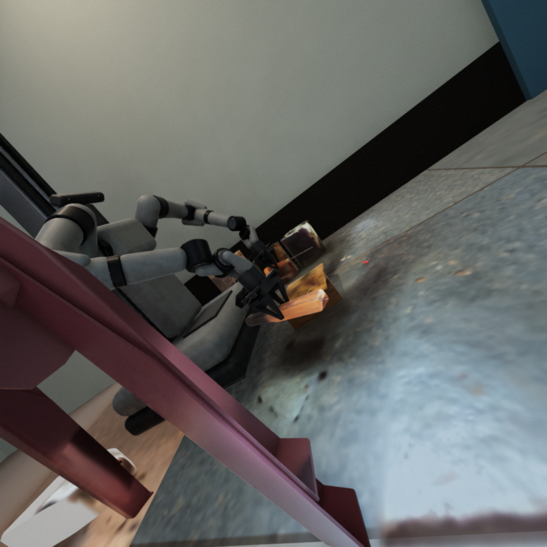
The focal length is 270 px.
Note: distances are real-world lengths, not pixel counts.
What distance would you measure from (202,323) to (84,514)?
1.906 ft

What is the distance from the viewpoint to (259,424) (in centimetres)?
35.0

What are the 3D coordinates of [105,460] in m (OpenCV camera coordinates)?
(-0.374, 0.417, 0.592)

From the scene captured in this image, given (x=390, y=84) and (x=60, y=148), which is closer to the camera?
(x=390, y=84)

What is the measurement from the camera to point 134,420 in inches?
32.79

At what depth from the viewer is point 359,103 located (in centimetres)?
134.9

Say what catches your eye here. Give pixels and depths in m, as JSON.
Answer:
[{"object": "dark red plastic chair", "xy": [28, 326], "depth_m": 0.239}, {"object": "rectangular block", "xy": [319, 301], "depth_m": 0.560}]

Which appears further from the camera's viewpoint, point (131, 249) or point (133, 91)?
point (133, 91)

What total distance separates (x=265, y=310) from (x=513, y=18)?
65.23 inches

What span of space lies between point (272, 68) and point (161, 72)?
58.8 centimetres

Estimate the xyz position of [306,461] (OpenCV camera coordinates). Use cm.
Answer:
(3.8, 21.8, 30.8)

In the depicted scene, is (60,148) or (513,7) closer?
(513,7)

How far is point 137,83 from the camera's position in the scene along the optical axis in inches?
56.47

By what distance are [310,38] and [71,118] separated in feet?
4.557

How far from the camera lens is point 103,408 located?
5.720 feet

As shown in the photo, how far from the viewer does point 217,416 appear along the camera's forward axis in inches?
8.65

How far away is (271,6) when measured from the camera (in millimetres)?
1254

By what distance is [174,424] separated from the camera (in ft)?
0.887
